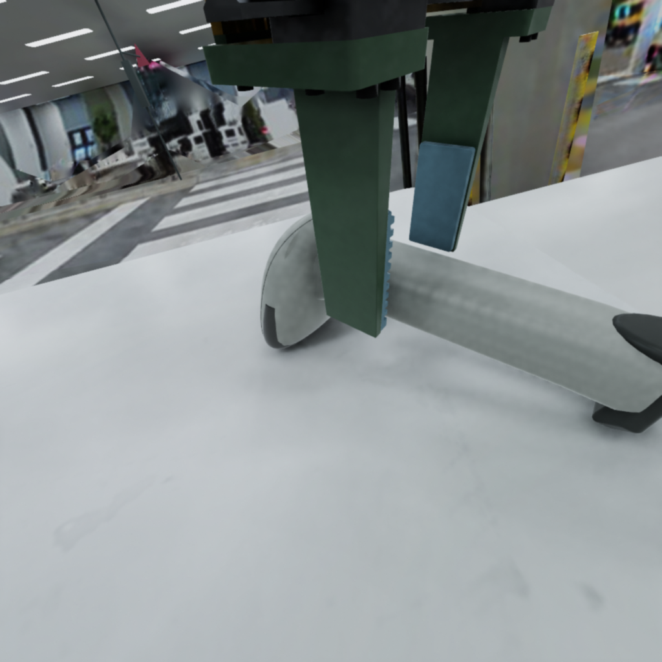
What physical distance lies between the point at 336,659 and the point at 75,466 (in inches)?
5.70

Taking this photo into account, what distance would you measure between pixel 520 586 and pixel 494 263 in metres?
0.184

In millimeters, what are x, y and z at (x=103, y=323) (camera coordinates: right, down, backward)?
(-191, -6, -269)

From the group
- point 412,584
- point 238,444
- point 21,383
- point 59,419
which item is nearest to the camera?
point 412,584

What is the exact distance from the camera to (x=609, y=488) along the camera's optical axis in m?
0.103

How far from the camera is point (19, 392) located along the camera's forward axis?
214 millimetres

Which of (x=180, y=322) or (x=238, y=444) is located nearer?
(x=238, y=444)

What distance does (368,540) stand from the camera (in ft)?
0.345

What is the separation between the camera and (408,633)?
0.086 metres

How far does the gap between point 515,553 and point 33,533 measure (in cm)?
18.1

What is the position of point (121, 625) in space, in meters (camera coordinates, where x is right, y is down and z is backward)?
(-0.066, 0.093, -0.101)

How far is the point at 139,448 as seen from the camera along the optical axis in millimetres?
155

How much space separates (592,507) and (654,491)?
0.066 ft

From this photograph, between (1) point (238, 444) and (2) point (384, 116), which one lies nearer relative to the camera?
(2) point (384, 116)

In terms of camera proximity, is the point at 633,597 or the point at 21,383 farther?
the point at 21,383

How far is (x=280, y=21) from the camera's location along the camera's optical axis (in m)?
0.051

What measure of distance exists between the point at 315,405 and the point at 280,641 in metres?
0.082

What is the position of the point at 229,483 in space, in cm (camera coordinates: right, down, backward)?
(-4.2, 6.3, -13.1)

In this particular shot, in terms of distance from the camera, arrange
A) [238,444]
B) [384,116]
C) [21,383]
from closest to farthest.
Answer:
[384,116], [238,444], [21,383]

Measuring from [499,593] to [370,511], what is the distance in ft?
0.136

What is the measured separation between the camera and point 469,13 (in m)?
0.105

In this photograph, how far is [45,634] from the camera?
0.103 meters

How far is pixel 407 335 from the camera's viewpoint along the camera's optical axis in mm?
180
